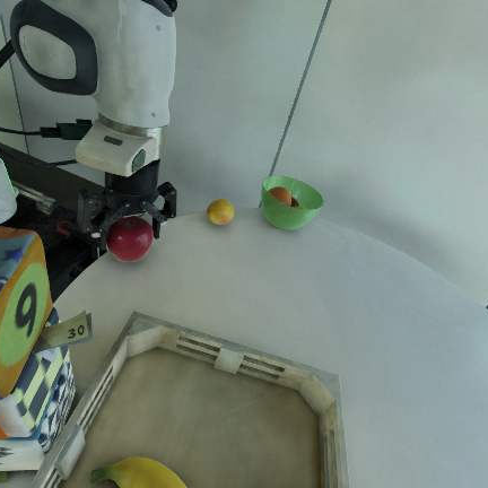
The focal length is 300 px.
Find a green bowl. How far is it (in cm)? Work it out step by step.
Location: (278, 211)
Edge pixels: (262, 202), (324, 202)
Span in pixels = 324 − 262 = 62 px
Physical span ≈ 15.2 cm
Depth = focal length × physical span / span in pixels = 300 × 15.2 / 62 = 73.5 cm
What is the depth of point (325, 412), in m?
0.376
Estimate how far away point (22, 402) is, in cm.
21.1
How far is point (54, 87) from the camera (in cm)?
34.4
